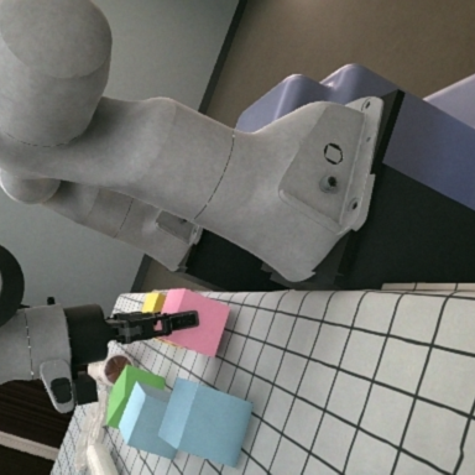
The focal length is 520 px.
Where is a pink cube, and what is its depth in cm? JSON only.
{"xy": [215, 322], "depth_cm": 69.4}
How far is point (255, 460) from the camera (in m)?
0.527
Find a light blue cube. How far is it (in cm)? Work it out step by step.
Pixel: (191, 408)
Opposite edges: (167, 409), (244, 435)
Apparent size = sqrt((244 - 167)**2 + (435 - 409)**2) = 81 px
Actual size ~ 9.2 cm
Distance from the camera = focal length * actual size / apparent size = 520 * 9.2 / 81 = 59.1 cm
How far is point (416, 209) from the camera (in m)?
0.559
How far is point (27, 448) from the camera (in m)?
1.730
